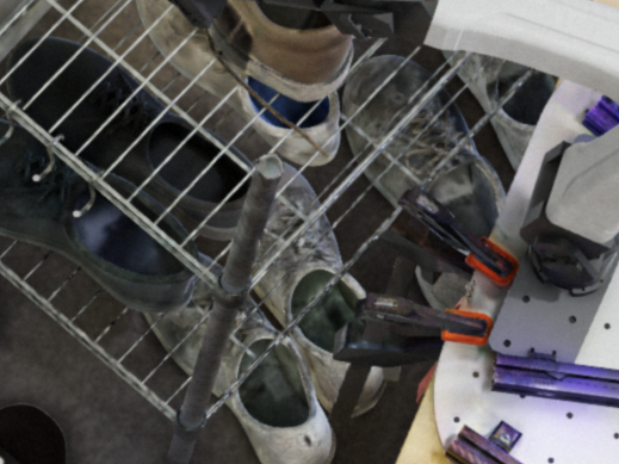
Is the clamp at column 472, row 327 nearer the camera than the spot at column 37, row 406, or is it the reverse?
The clamp at column 472, row 327 is nearer the lens.
distance from camera to the spot at column 311, row 379, in meters?
Roughly 4.07 m from the viewpoint.
Compare the depth of the spot at column 537, row 336 and the spot at column 387, row 88; which is closer to the camera?
The closer one is the spot at column 537, row 336.
What's the depth to the spot at column 356, row 94, in meters?
The camera is 4.19 m from the spot at column 356, row 94.
